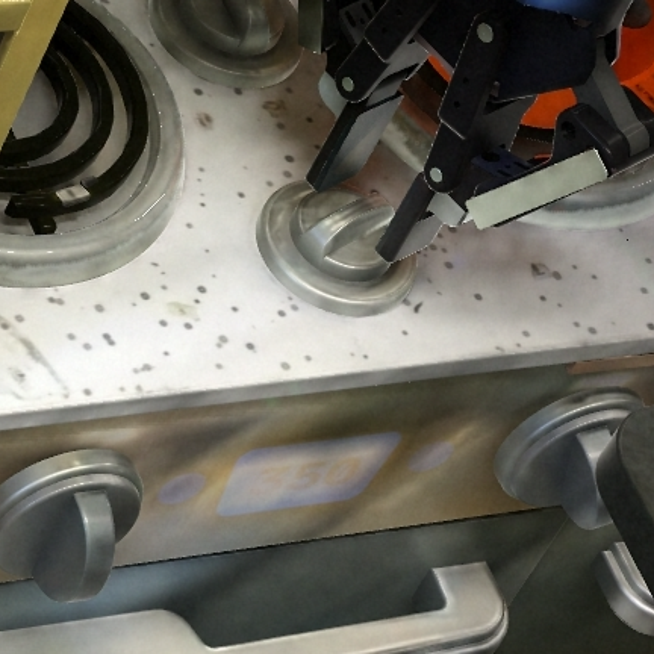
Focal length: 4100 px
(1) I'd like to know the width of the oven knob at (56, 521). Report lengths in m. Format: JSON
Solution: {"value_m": 0.03}
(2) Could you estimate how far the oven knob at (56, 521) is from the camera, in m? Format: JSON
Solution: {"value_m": 1.25}
